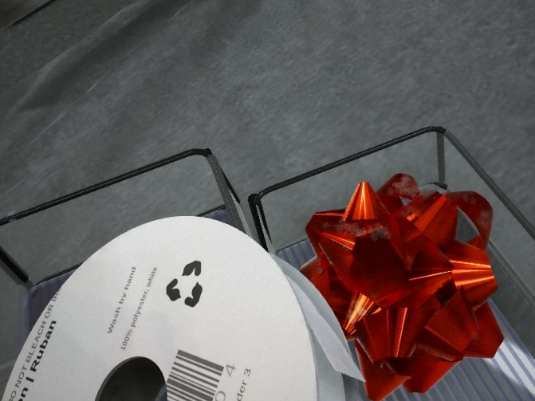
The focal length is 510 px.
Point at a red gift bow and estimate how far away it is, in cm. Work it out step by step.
Pixel: (384, 276)
Endpoints: (364, 182), (461, 359)
Span in pixels = sqrt((461 - 364)**2 + (359 - 182)**2) = 202 px
Physical span ~ 5.8 cm
Depth = focal length * physical span / span in pixels = 510 * 5.8 / 202 = 14.6 cm
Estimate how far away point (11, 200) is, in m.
0.256
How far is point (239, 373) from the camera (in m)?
0.092
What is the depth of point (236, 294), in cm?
10.1
